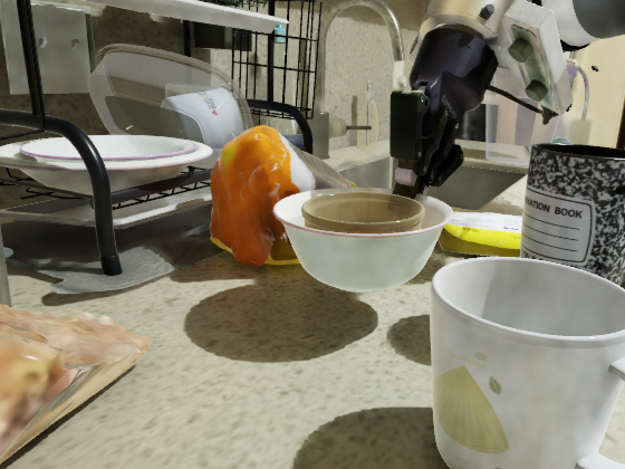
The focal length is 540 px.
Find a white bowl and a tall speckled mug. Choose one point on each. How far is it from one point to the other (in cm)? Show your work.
White bowl: pixel (357, 256), depth ≈ 39.3 cm
Tall speckled mug: pixel (578, 208), depth ≈ 38.6 cm
Gap across the image ≈ 16.2 cm
Depth gap = 39.3 - 38.6 = 0.7 cm
Straight-line distance = sqrt(gap across the image^2 + depth gap^2) = sqrt(16.2^2 + 0.7^2) = 16.2 cm
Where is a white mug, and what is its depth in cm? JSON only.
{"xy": [507, 372], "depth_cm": 24.5}
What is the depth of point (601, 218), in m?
0.385
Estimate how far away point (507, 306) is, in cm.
34.0
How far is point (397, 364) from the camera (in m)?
0.403
